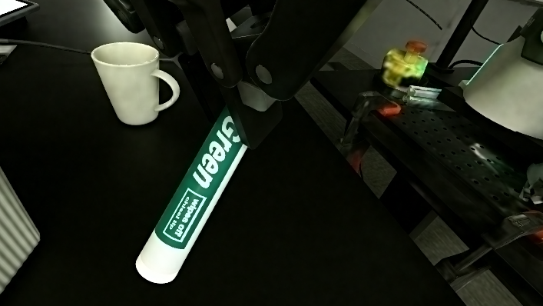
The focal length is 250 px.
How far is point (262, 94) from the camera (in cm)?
7.1
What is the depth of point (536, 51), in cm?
31.5
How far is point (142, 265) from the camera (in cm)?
10.2
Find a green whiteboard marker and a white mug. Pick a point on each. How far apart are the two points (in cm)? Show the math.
Green whiteboard marker: at (149, 264), depth ≈ 10.1 cm
White mug: at (139, 88), depth ≈ 34.5 cm
Gap across the image ≈ 17.4 cm
Depth gap = 34.5 - 10.1 = 24.4 cm
Total distance = sqrt(gap across the image^2 + depth gap^2) = sqrt(17.4^2 + 24.4^2) = 30.0 cm
